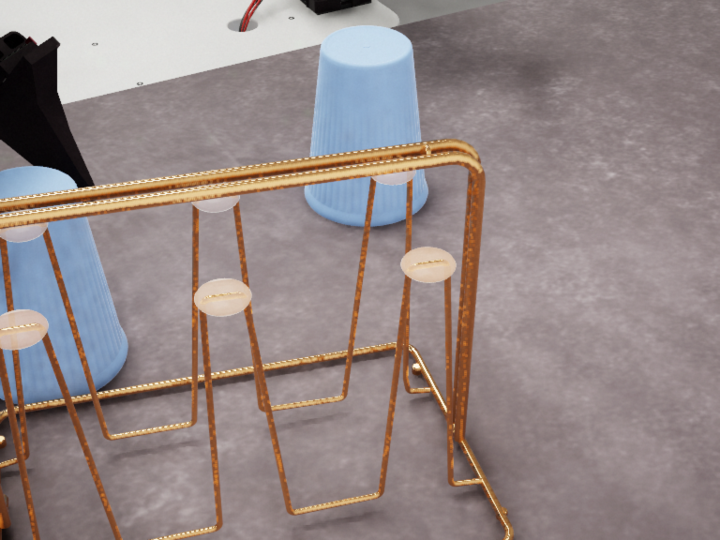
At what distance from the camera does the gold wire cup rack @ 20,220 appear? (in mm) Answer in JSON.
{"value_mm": 461}
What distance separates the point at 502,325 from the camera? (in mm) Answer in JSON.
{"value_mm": 676}
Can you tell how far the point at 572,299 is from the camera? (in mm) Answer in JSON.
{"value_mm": 695}
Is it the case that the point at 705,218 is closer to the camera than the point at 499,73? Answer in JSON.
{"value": true}
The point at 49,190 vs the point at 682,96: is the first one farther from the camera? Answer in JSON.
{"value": false}
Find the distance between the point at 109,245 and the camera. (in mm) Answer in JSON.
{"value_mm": 738}
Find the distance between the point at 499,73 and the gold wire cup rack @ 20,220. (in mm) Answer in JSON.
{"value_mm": 525}
